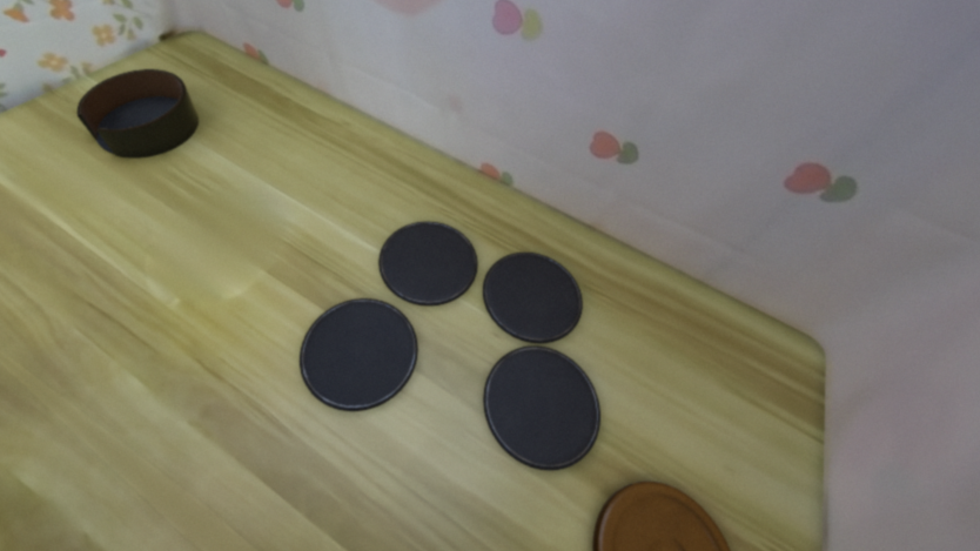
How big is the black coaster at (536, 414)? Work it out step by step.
Physical span ≈ 10.9 cm
Opposite edges: (502, 447), (581, 368)
Apparent span = √((581 - 502)² + (447 - 368)²) = 112 px
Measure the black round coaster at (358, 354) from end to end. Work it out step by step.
Physical span ≈ 11.0 cm
Opposite edges: (316, 397), (401, 312)
Apparent span = √((401 - 316)² + (397 - 312)²) = 120 px
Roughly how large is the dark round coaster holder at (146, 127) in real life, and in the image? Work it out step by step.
Physical span ≈ 13.2 cm
Opposite edges: (93, 137), (187, 90)
Apparent span = √((187 - 93)² + (137 - 90)²) = 105 px
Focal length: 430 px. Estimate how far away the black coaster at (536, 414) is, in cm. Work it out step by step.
Distance from the camera = focal length · physical span / apparent span = 430 · 10.9 / 112 = 41.8 cm
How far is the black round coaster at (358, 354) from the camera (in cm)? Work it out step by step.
Distance from the camera = focal length · physical span / apparent span = 430 · 11.0 / 120 = 39.4 cm
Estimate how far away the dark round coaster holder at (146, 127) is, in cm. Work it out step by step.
Distance from the camera = focal length · physical span / apparent span = 430 · 13.2 / 105 = 54.1 cm
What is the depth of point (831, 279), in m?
0.438
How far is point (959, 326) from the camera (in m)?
0.354
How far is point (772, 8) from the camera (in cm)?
31.1
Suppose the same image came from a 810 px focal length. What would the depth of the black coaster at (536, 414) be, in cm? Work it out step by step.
Distance from the camera = focal length · physical span / apparent span = 810 · 10.9 / 112 = 78.8 cm
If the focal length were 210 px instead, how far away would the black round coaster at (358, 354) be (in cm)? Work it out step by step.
Distance from the camera = focal length · physical span / apparent span = 210 · 11.0 / 120 = 19.2 cm
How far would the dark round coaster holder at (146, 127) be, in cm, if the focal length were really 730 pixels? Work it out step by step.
Distance from the camera = focal length · physical span / apparent span = 730 · 13.2 / 105 = 91.8 cm
